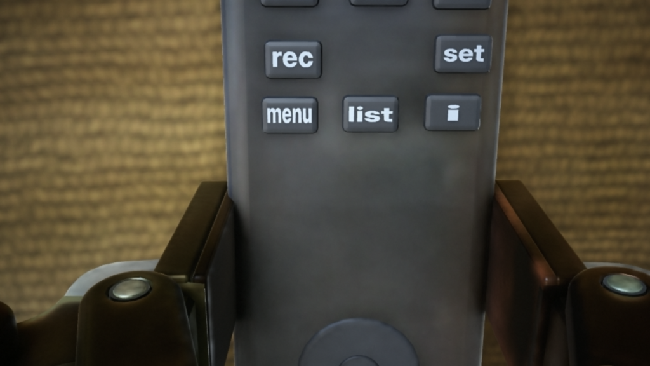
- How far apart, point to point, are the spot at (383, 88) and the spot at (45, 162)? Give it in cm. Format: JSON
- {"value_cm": 9.0}
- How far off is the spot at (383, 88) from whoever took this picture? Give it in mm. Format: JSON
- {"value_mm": 105}
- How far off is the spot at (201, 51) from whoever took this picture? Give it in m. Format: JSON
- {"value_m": 0.155}
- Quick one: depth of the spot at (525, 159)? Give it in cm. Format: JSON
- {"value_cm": 16.6}
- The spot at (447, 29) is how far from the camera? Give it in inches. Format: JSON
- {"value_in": 4.1}
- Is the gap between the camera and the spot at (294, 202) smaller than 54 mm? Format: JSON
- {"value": false}
